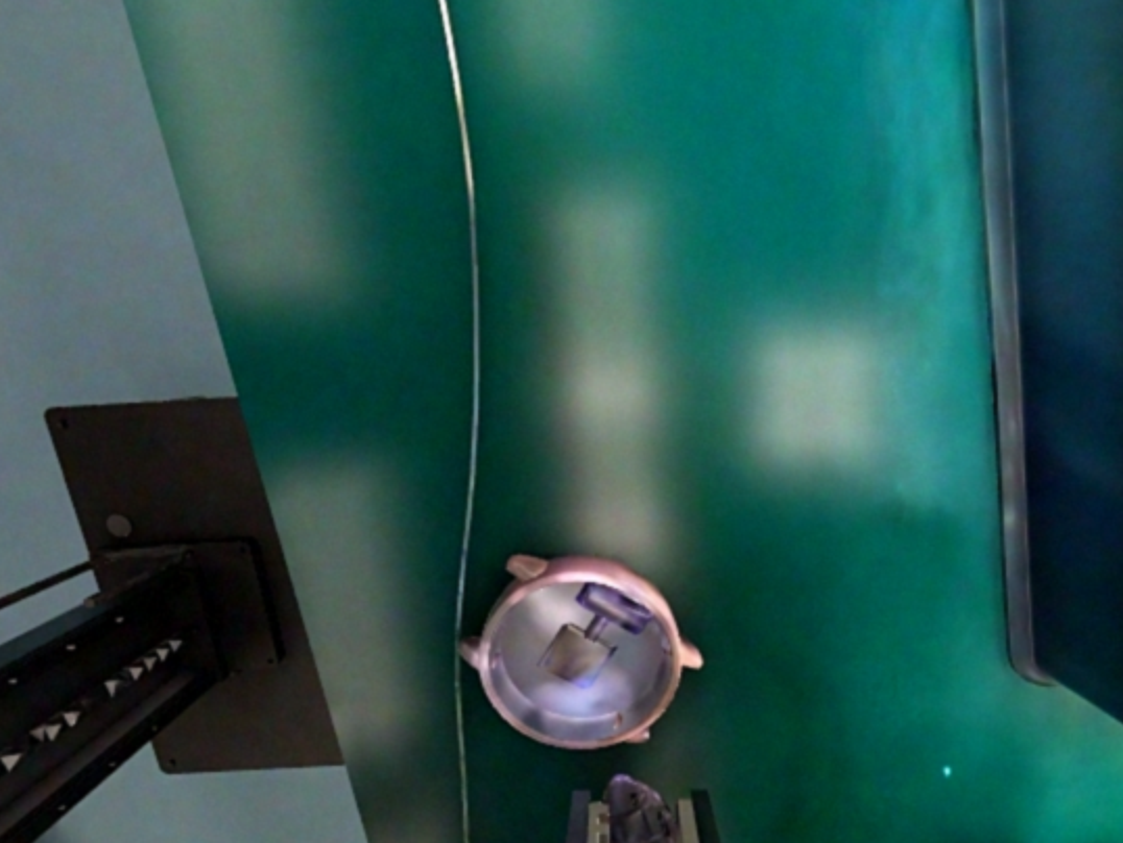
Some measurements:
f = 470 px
> Quick check: the pink round watch case @ column 550, row 658 wider than 0.08 m?
A) No
B) Yes
A
